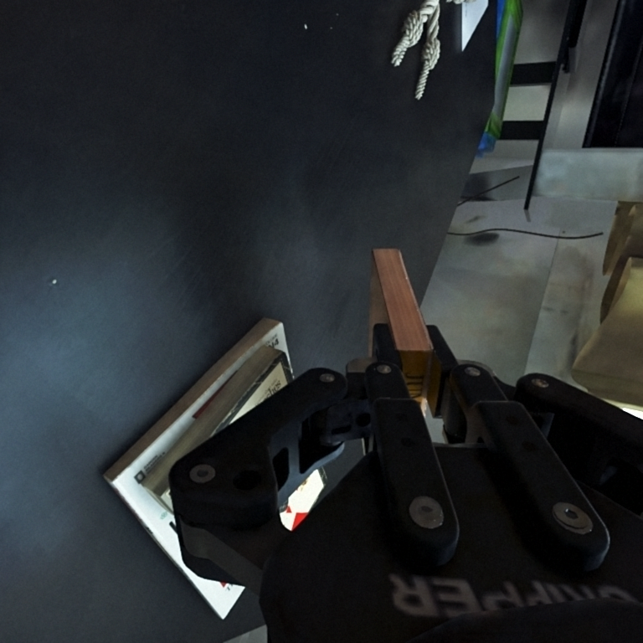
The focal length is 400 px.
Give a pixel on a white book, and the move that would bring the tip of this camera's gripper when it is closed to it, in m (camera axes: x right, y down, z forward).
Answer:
[161,435], offset (-0.117, 0.049, 0.034)

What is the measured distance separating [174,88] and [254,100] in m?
0.055

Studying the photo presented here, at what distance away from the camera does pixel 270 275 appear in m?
0.273

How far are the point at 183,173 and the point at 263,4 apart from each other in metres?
0.106

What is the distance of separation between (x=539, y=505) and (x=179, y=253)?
0.604 ft

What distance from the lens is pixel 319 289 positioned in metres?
0.336

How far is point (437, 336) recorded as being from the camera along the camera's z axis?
0.154 meters

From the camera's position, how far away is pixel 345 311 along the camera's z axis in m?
0.391

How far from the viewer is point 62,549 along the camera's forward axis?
18.2cm

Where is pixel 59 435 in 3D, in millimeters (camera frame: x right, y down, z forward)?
(-111, 49, 169)

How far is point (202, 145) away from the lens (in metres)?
0.199

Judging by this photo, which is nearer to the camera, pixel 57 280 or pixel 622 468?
pixel 622 468

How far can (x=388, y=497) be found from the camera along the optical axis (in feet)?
0.250

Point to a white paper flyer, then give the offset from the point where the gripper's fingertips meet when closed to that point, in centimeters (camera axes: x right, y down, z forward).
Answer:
[469,13], offset (15.4, -40.4, 33.8)

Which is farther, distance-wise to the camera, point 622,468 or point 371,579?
point 622,468

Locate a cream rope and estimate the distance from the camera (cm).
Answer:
(433, 50), 39.9 cm

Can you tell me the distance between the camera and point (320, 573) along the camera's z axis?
67 mm

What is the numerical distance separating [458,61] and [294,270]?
428 mm

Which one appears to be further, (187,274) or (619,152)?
(619,152)

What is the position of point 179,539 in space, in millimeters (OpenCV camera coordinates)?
(-32, 50, 91)
